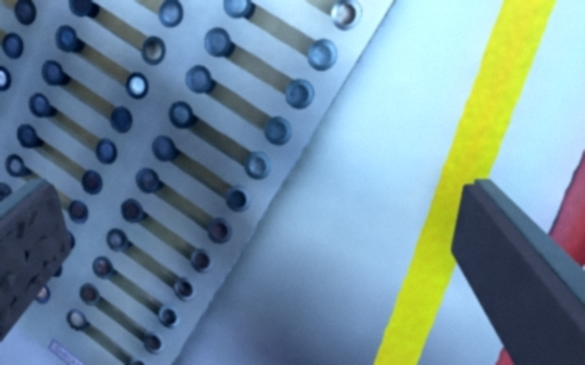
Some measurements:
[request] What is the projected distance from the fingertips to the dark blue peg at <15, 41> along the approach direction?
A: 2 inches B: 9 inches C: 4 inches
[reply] C
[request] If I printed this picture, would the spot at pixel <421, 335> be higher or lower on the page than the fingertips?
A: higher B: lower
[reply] B
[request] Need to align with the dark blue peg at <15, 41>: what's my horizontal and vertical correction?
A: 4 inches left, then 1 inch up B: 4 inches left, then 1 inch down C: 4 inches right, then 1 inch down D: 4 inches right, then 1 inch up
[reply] A
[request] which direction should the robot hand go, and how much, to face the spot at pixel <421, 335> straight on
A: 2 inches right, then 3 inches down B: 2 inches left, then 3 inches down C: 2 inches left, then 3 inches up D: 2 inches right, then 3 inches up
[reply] A
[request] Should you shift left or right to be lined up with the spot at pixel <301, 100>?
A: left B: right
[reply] B
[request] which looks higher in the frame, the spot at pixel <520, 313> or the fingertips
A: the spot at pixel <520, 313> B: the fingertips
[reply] B
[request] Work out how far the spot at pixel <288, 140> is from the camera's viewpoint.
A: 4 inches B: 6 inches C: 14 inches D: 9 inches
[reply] B
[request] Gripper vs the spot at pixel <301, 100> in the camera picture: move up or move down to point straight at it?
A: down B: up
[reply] B
